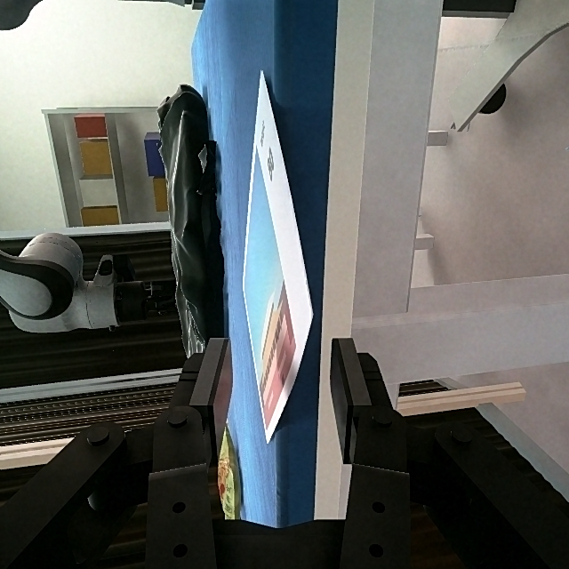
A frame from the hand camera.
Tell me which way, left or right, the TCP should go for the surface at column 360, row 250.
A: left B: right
B
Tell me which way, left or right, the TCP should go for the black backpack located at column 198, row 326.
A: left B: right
A
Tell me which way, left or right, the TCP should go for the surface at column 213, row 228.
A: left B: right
A
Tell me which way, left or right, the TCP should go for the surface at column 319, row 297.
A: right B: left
A
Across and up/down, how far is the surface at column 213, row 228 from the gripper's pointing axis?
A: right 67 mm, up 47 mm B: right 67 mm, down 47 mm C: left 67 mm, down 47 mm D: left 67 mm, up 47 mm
C
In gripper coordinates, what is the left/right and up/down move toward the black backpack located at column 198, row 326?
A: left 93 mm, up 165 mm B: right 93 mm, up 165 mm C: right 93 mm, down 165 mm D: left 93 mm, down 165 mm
D
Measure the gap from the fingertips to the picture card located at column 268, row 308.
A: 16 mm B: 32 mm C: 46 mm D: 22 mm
B
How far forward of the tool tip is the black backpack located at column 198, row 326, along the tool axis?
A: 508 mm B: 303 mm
B
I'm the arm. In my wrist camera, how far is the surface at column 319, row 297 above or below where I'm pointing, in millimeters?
Up 15 mm.
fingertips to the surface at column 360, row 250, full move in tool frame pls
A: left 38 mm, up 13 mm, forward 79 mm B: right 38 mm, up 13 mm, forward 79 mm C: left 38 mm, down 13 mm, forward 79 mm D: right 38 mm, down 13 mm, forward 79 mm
B
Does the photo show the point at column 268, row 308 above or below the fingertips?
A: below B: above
B
